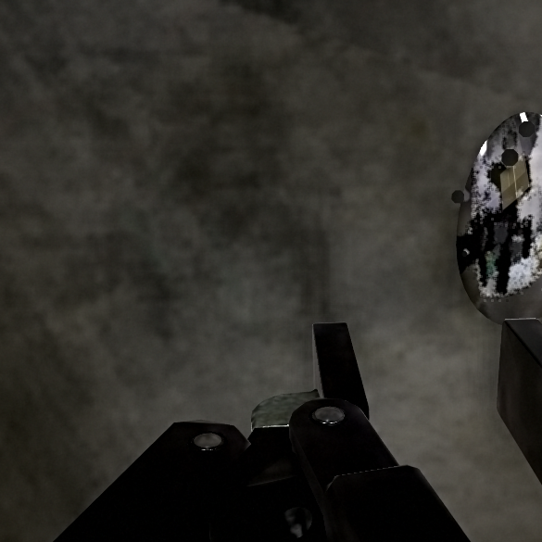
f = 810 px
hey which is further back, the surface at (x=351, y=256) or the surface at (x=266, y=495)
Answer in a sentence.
That would be the surface at (x=351, y=256).

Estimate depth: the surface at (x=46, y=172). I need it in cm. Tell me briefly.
Maybe 17.5 cm.

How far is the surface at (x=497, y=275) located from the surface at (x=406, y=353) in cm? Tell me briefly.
Just about 2.7 cm.

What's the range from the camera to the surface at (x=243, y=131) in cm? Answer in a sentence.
I'd estimate 17.4 cm.

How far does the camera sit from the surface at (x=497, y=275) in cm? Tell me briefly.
Estimated at 18.3 cm.

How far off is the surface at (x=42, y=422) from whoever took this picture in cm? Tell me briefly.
About 19.2 cm from the camera.

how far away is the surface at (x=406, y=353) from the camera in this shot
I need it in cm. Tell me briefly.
Depth: 19.1 cm.

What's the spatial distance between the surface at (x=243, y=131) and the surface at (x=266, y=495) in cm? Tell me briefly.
approx 8.5 cm

